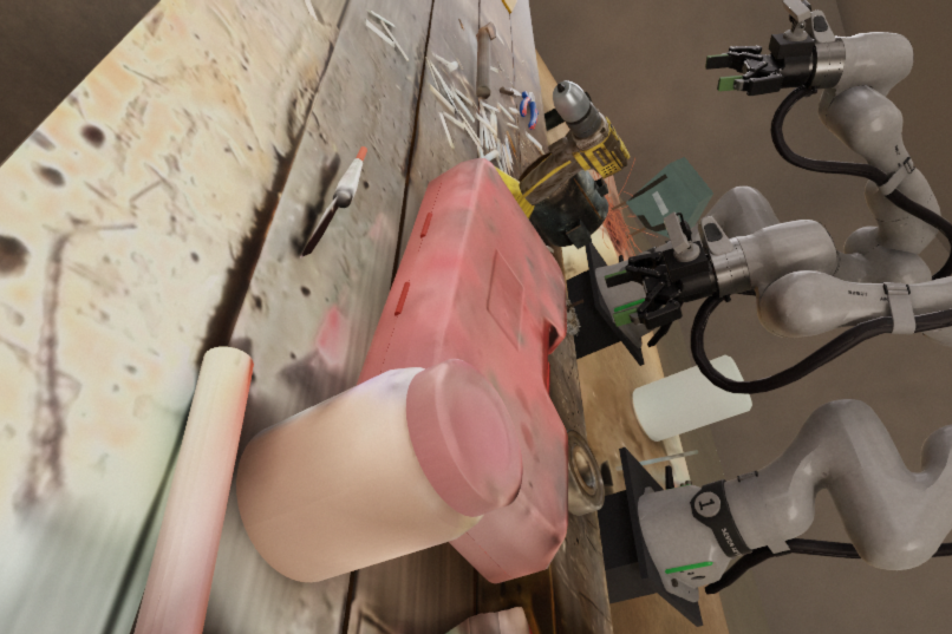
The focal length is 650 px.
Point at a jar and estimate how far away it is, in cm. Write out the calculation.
Position in the image: (331, 509)
Edge pixels: (316, 403), (380, 561)
Apparent size = √((380 - 316)² + (561 - 403)²) = 170 px
Real size ≈ 10.6 cm
Depth = focal length · real size / apparent size = 650 · 10.6 / 170 = 40.5 cm
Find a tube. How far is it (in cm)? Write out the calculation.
Position in the image: (163, 597)
Edge pixels: (165, 510), (222, 524)
Apparent size = √((222 - 165)² + (524 - 510)²) = 59 px
Real size ≈ 3.2 cm
Depth = focal length · real size / apparent size = 650 · 3.2 / 59 = 35.3 cm
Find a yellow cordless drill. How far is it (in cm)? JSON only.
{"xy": [597, 152], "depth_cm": 92.6}
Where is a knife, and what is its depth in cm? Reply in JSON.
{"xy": [341, 197], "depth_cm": 62.6}
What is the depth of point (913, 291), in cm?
89.7
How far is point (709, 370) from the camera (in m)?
1.046
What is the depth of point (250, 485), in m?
0.413
